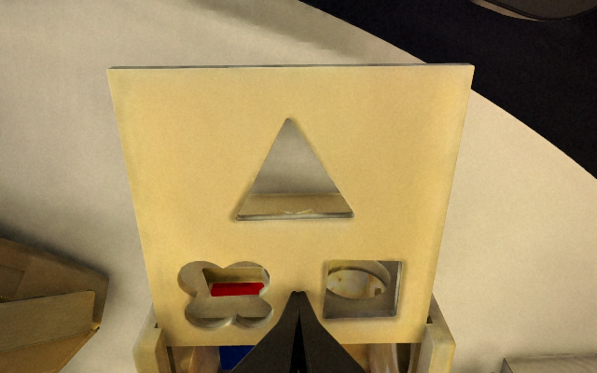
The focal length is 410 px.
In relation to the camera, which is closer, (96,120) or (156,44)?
(156,44)

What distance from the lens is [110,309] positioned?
1.140 ft

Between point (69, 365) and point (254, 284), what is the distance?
0.781 ft

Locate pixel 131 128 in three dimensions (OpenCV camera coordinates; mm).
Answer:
(-59, -20, 142)

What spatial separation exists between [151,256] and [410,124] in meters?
0.114

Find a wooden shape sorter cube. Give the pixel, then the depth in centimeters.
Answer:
[376,144], 14.6 centimeters

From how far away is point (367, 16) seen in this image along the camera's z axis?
94.3 cm

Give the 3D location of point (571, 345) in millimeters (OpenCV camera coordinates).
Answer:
(252, 147, 375)

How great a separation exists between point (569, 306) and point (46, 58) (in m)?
0.448

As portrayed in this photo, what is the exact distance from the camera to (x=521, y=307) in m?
0.354

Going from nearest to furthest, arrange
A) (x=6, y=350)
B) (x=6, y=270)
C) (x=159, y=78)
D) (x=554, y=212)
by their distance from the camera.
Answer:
(x=159, y=78), (x=6, y=350), (x=6, y=270), (x=554, y=212)

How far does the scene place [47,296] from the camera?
0.251m

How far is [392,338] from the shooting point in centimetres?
18.9

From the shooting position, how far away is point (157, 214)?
0.518 ft

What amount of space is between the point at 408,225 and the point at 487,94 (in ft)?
3.284

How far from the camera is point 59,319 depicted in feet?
0.882

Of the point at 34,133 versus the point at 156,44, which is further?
the point at 34,133

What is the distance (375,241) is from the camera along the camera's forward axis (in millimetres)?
165
